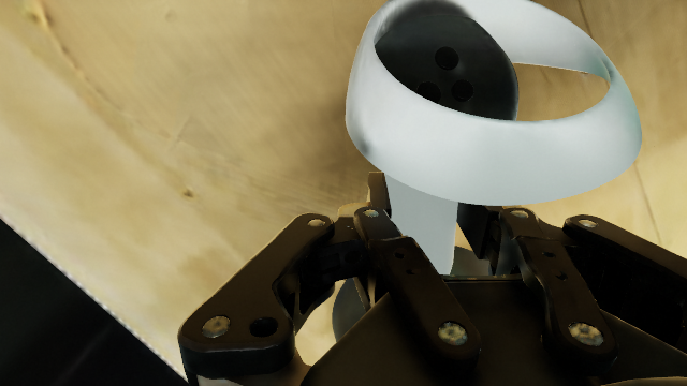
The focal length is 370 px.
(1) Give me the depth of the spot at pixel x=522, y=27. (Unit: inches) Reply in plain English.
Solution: 5.4 inches, roughly.
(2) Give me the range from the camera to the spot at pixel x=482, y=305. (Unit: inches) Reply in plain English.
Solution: Depth: 3.4 inches.
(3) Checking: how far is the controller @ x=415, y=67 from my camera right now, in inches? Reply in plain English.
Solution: It's about 5.1 inches away.
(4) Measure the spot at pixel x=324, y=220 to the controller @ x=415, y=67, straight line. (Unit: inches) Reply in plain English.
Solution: That's roughly 2.5 inches.
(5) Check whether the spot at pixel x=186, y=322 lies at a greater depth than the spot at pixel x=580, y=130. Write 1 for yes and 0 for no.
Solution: 0
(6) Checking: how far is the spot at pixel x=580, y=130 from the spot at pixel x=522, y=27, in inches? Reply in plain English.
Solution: approx 2.1 inches
